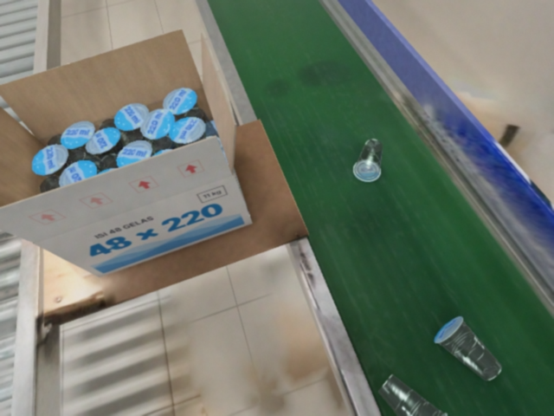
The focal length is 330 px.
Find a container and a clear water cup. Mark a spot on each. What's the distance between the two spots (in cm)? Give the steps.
Container: at (114, 116), depth ≈ 60.6 cm
Clear water cup: at (371, 163), depth ≈ 70.6 cm
Gap in the image plane ≈ 50.3 cm
Depth gap = 70.6 - 60.6 = 10.0 cm
Straight-line distance = sqrt(gap in the image plane^2 + depth gap^2) = sqrt(50.3^2 + 10.0^2) = 51.3 cm
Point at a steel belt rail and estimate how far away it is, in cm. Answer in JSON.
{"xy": [331, 340], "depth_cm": 55.9}
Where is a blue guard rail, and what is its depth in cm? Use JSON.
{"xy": [504, 186], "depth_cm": 64.0}
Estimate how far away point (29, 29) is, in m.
1.14
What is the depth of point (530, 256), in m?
0.61
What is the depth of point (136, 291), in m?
0.62
